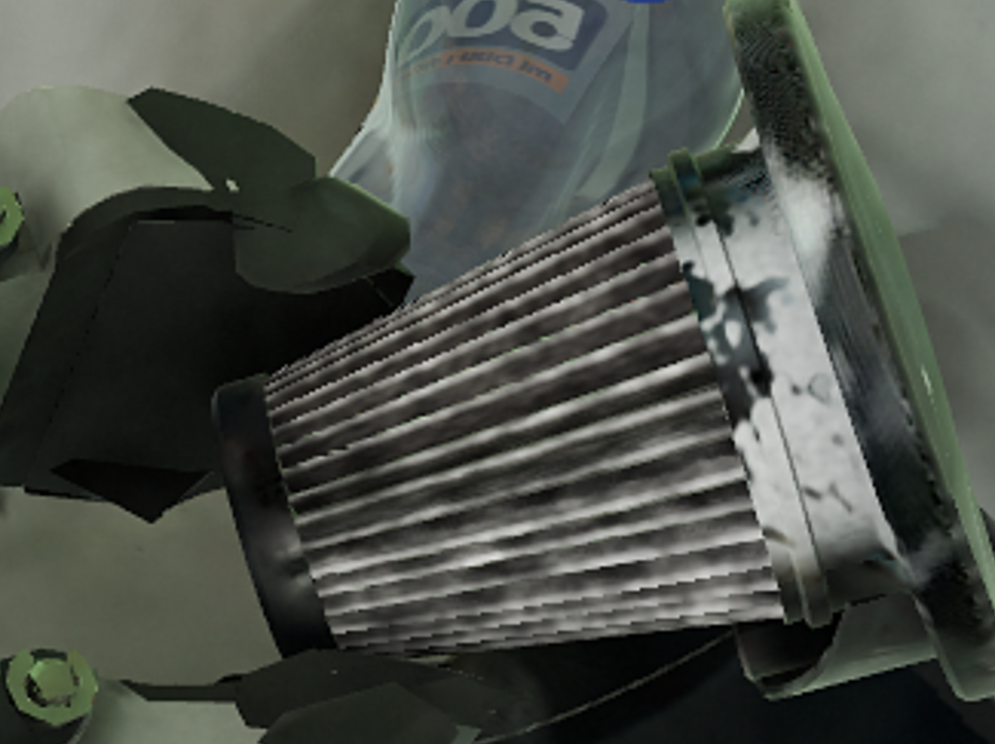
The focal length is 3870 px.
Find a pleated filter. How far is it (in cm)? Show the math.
Location: (396, 518)
Edge pixels: (239, 532), (924, 327)
Span in the image = √((924 - 239)² + (532 - 327)²) = 715 px
Physical span ≈ 7.5 cm
Depth = focal length · physical span / span in the image = 3870 · 7.5 / 715 = 40.6 cm
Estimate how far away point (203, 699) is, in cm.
39.1
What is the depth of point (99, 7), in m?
0.698
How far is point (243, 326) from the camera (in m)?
0.415
